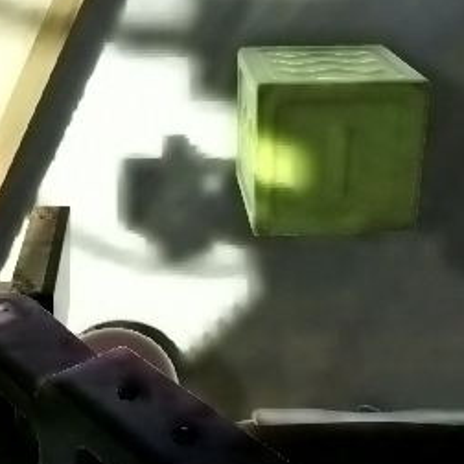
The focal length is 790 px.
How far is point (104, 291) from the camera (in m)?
0.326
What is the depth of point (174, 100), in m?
0.300
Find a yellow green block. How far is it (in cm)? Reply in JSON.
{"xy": [321, 148], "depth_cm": 25.3}
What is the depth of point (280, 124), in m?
0.249
